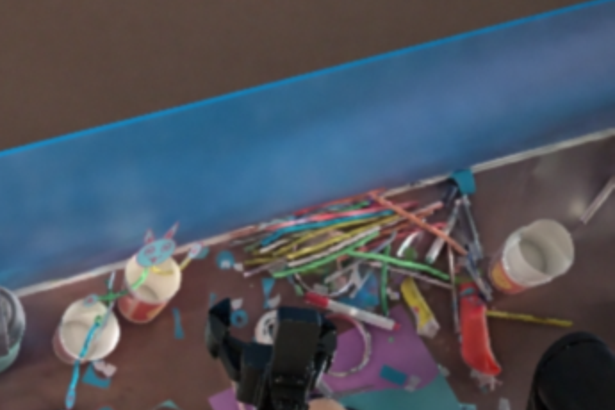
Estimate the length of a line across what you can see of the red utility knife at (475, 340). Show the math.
Actual span: about 10.4 cm
Endpoints: (465, 297), (484, 373)
Span in pixels = sqrt((484 - 465)^2 + (373 - 297)^2) = 78 px
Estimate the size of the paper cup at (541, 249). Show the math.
Actual span: about 8.9 cm
Endpoints: (504, 265), (570, 238)
Span in pixels = sqrt((570 - 504)^2 + (265 - 238)^2) = 71 px
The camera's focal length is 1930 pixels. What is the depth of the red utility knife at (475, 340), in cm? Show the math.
Distance from the camera = focal length * actual span / span in pixels = 1930 * 10.4 / 78 = 257.3 cm
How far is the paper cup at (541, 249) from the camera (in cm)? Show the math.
Distance from the camera = focal length * actual span / span in pixels = 1930 * 8.9 / 71 = 241.9 cm
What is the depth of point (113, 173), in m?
2.12
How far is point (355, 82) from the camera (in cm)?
205.8
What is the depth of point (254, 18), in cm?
263.1
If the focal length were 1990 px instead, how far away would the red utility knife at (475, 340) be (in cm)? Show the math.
Distance from the camera = focal length * actual span / span in pixels = 1990 * 10.4 / 78 = 265.3 cm
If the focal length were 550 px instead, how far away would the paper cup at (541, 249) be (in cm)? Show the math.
Distance from the camera = focal length * actual span / span in pixels = 550 * 8.9 / 71 = 68.9 cm
